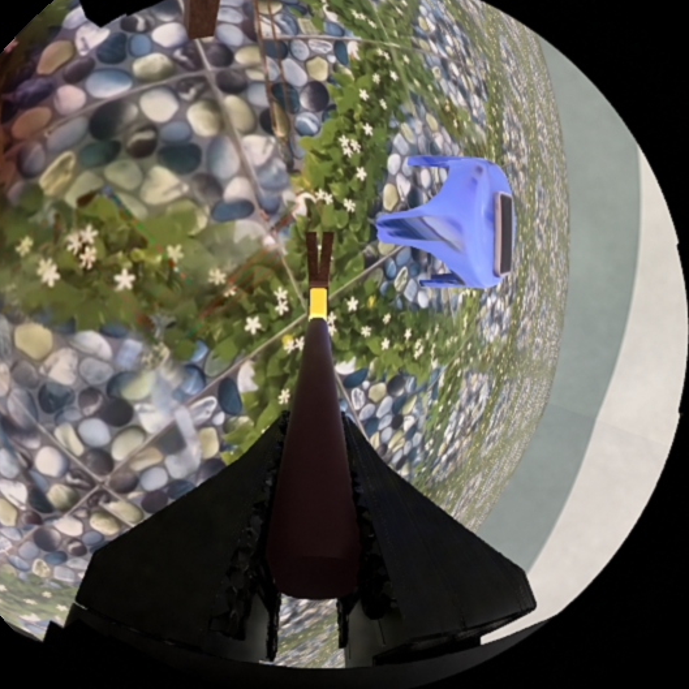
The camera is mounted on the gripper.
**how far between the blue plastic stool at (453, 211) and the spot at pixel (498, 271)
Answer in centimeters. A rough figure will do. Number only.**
13

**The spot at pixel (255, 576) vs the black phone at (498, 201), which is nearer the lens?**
spot at pixel (255, 576)

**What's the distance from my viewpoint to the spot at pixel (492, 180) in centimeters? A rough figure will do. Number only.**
38

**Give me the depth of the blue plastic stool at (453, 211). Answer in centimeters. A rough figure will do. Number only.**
37

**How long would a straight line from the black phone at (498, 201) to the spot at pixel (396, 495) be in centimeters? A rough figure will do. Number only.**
47

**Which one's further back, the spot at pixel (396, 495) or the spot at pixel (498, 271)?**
spot at pixel (498, 271)

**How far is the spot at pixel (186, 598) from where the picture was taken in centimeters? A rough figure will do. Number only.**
2

